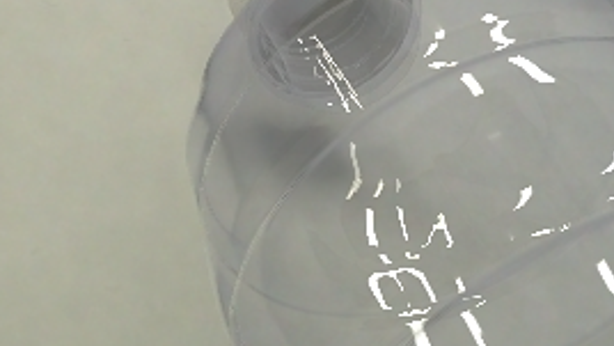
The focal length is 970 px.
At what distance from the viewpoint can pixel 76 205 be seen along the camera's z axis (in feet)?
0.532

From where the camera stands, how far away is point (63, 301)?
0.467 feet

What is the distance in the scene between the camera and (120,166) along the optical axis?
0.576ft

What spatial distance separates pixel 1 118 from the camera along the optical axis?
0.580 feet

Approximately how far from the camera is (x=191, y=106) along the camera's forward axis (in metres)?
0.201

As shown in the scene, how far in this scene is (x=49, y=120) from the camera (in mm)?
181

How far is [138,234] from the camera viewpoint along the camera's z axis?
161mm

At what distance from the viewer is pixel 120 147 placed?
180mm

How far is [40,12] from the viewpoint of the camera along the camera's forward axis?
0.215 meters

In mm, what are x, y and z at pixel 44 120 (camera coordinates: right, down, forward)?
(-50, -10, 180)
